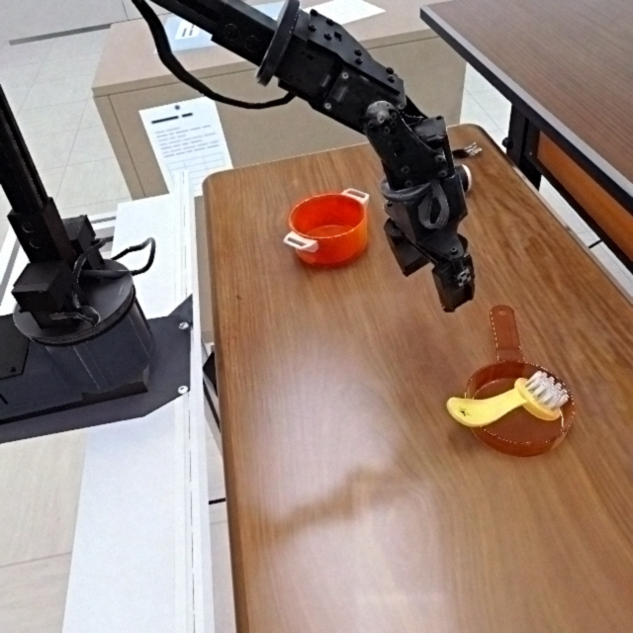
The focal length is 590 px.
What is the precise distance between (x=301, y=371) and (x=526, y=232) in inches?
12.00

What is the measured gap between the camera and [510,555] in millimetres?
399

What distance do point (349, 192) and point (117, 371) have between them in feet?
1.088

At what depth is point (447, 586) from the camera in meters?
0.390

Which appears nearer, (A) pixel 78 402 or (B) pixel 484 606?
(B) pixel 484 606

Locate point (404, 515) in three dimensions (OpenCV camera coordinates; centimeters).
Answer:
(6.4, 14.6, 42.8)

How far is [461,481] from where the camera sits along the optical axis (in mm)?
443

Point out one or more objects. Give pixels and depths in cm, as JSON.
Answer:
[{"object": "yellow brush", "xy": [540, 402], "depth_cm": 45.1}, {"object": "orange container", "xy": [334, 233], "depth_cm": 68.3}]

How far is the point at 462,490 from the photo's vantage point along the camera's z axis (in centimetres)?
43.7

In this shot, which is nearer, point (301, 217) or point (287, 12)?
point (287, 12)

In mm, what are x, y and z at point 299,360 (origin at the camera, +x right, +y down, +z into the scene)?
(-16, 41, 549)

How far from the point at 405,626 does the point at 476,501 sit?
0.103 metres

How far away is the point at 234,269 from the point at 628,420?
1.360ft

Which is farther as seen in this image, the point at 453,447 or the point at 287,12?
the point at 453,447

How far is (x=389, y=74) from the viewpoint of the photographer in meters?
0.369

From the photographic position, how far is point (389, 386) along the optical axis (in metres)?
0.516

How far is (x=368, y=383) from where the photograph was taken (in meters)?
0.521

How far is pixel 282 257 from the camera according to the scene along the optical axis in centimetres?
66.5
